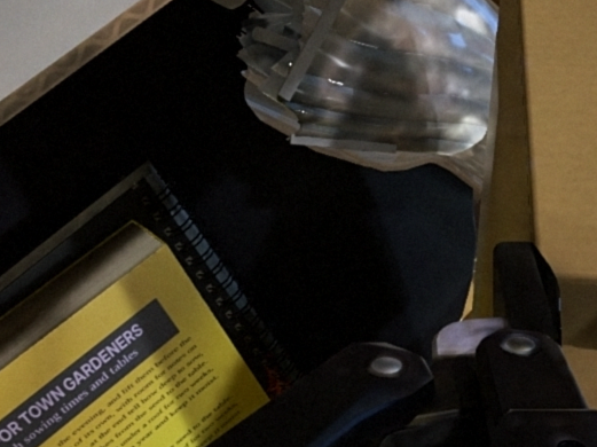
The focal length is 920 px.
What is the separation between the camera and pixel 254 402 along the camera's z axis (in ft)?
1.265

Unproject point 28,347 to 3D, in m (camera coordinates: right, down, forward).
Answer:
(-0.091, 0.042, 0.325)

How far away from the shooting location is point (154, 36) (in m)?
0.388

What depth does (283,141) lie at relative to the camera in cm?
42.7

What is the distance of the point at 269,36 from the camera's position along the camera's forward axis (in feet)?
1.156

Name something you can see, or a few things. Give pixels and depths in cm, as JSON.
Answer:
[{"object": "black spiral notebook", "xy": [163, 205], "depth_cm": 36.8}]

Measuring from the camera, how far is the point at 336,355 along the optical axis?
12.3cm

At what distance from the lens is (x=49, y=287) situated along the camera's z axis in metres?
0.349

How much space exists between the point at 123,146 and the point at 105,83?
0.085 ft

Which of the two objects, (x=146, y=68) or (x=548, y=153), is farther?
(x=146, y=68)

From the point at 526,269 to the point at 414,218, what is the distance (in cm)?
32.3

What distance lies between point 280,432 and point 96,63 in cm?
29.5

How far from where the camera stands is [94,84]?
37.8 centimetres

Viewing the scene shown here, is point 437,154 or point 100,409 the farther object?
point 437,154

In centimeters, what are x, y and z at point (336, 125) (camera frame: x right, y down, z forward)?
(1.5, -3.9, 36.6)

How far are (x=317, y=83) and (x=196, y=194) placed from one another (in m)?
0.083

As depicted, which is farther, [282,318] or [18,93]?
[282,318]

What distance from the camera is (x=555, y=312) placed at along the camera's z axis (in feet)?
0.448
